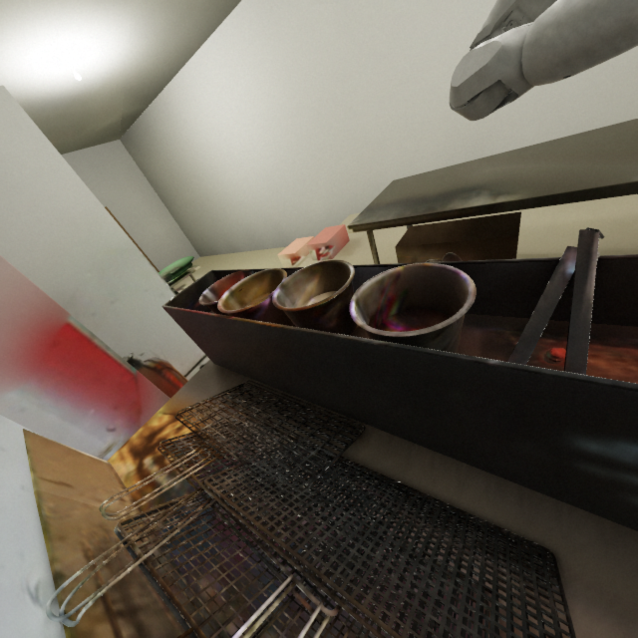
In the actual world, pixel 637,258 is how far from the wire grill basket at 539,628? 362 millimeters.
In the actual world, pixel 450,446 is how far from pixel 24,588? 503 millimeters.
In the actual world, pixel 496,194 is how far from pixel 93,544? 1571 millimeters.
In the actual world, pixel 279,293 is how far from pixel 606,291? 461 millimeters.
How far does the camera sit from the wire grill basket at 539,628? 209 millimeters.
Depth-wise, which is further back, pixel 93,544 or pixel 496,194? Pixel 496,194.
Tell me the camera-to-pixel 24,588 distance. 237 millimeters.
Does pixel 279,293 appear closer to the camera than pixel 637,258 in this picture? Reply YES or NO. NO.
